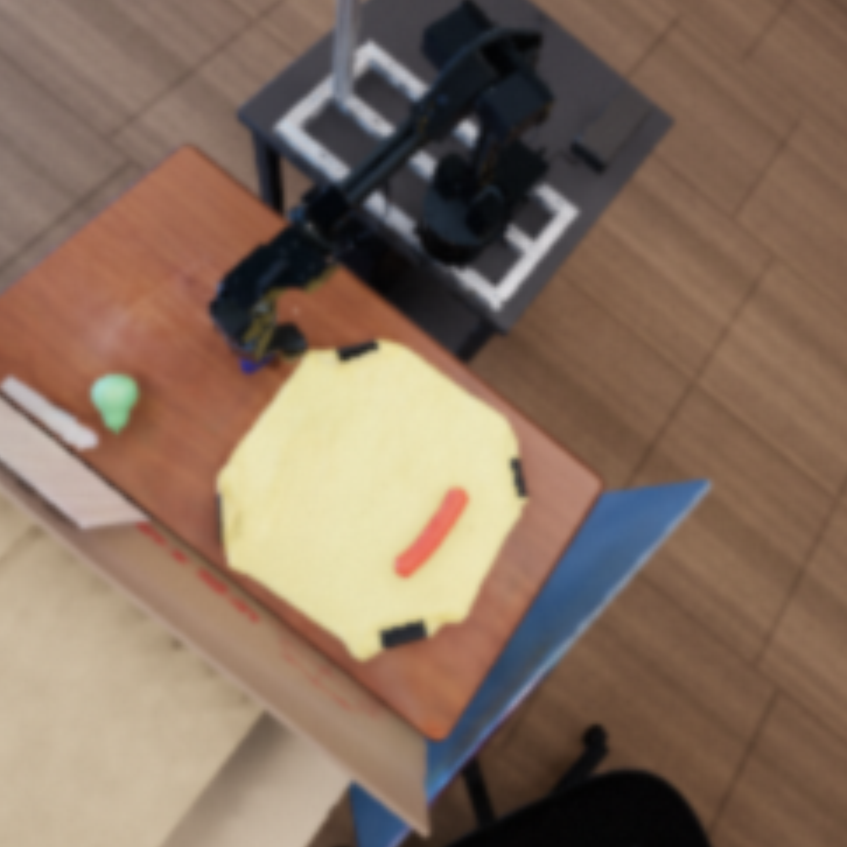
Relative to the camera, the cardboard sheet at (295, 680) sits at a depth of 57.5 cm.
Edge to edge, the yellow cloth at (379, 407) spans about 30.1 cm.
